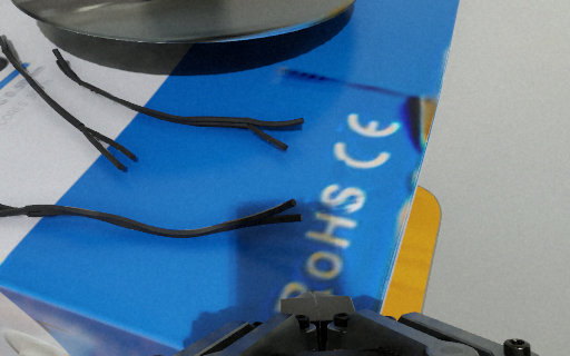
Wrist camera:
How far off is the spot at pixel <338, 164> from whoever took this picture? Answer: About 28.2cm
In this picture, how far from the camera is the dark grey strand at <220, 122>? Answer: About 30.2cm
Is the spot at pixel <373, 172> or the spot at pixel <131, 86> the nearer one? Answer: The spot at pixel <373, 172>
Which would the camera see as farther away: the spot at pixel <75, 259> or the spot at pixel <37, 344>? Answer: The spot at pixel <37, 344>
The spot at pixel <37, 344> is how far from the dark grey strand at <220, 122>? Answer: About 17.5cm
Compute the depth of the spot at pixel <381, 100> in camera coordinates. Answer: About 31.8cm
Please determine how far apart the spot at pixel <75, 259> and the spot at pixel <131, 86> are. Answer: About 13.3cm
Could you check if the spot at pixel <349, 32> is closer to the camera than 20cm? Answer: No
